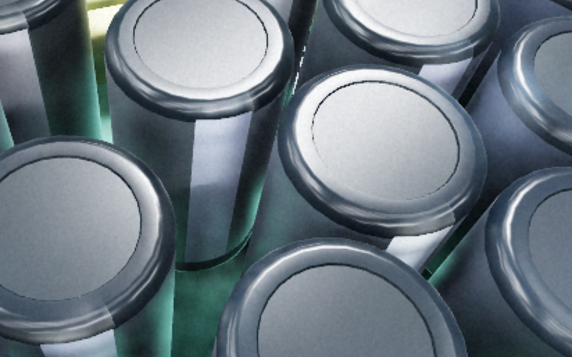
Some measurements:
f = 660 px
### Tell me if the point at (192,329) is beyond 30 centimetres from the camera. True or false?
false

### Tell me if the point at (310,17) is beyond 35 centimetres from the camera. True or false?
false

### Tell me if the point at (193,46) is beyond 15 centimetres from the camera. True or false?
false

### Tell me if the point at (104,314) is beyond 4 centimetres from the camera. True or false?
true

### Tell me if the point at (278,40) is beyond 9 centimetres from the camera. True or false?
true

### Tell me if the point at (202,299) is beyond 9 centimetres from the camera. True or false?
true

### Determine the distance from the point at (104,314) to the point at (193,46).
about 5.3 centimetres

